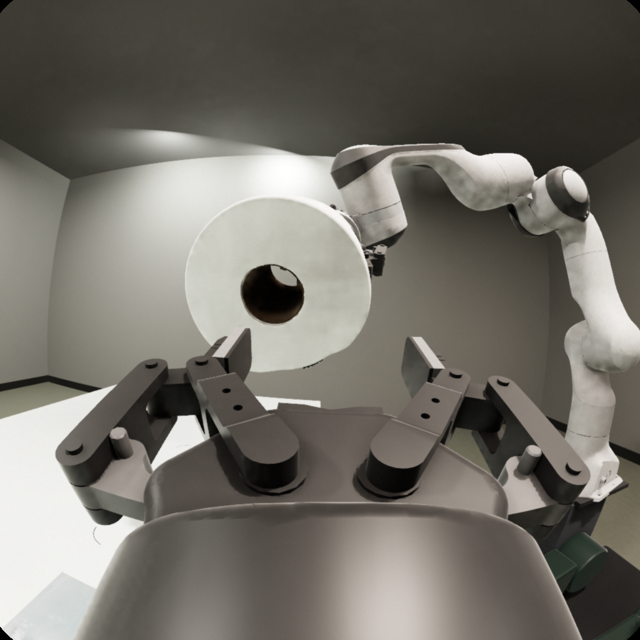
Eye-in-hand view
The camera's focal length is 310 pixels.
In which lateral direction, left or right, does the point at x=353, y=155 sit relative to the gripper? right
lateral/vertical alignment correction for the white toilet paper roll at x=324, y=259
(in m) 0.003 m left, then 0.036 m up
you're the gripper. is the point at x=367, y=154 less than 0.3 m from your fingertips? no
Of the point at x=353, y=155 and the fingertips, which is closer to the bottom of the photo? the fingertips
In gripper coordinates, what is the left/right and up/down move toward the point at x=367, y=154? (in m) 0.063 m right, then 0.173 m up
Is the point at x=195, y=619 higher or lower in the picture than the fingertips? lower
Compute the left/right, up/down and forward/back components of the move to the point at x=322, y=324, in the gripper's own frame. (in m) 0.004 m left, then 0.011 m down, then 0.069 m forward
